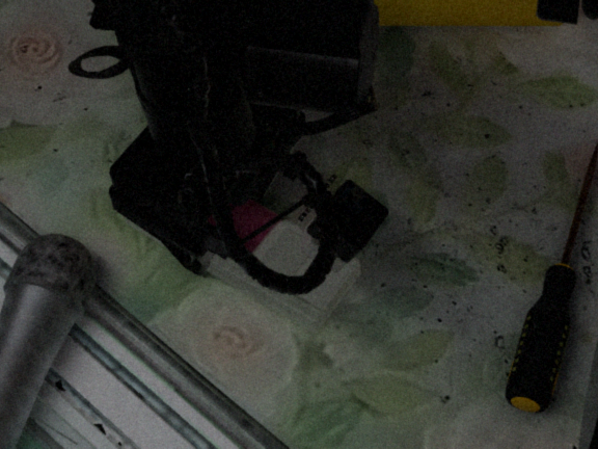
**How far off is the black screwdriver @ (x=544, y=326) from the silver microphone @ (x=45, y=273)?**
29.3 cm

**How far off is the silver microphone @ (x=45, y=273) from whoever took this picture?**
78.8 cm

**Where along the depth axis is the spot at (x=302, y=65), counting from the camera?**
66.8 cm

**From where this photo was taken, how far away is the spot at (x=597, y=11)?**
67.6 cm

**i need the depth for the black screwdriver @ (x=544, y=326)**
78.7 cm

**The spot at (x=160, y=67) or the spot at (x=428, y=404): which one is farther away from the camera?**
the spot at (x=428, y=404)

